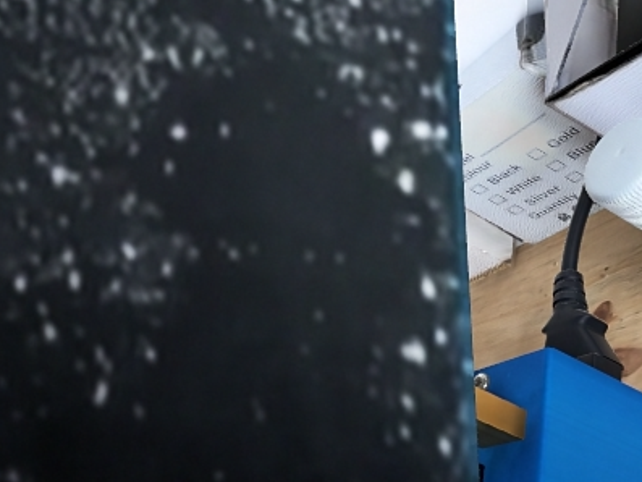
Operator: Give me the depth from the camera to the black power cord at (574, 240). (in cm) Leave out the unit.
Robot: 37.1
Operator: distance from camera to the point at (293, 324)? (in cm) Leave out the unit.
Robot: 12.5
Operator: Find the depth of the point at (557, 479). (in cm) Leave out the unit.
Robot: 29.2
